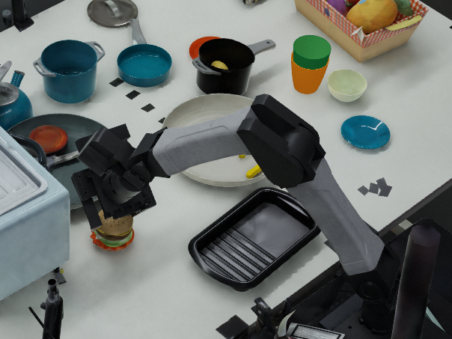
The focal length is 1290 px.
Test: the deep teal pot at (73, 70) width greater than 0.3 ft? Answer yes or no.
yes
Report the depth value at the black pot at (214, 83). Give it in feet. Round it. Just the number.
9
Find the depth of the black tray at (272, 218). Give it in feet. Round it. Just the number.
8
